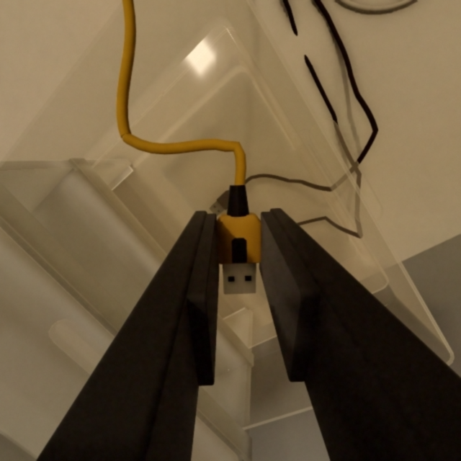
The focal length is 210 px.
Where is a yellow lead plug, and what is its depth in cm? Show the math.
Location: (241, 263)
Edge pixels: (239, 185), (239, 293)
Apparent size = 293 − 185 = 108 px
True size ≈ 3.9 cm
Depth = focal length × true size / apparent size = 210 × 3.9 / 108 = 7.6 cm
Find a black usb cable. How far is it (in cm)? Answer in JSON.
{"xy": [369, 115], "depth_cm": 14.5}
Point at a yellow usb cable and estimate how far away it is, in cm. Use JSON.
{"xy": [131, 19], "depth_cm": 6.7}
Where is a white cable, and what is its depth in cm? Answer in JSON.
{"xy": [366, 8], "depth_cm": 15.6}
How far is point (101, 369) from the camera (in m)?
0.021
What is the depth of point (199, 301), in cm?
3.2
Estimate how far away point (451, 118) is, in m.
0.174
